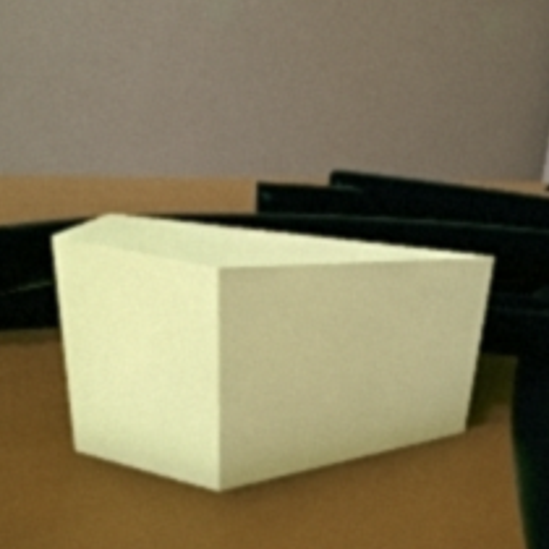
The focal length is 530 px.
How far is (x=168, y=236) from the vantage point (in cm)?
8.6

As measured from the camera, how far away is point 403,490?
8.0cm

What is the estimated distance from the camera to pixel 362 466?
0.284ft

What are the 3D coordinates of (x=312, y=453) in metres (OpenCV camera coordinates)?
(0.007, 0.029, 0.085)

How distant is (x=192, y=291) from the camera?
0.245 ft

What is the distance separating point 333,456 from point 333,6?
1.516 metres

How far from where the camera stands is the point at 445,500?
0.254 ft

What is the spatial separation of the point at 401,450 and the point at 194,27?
133.7 cm

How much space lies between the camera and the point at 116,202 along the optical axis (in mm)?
295

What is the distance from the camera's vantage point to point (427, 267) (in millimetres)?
81

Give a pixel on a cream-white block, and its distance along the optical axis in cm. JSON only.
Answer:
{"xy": [244, 351], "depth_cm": 7.6}

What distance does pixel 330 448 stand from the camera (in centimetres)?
8.6

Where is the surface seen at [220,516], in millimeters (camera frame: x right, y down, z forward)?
(-6, 35, 78)
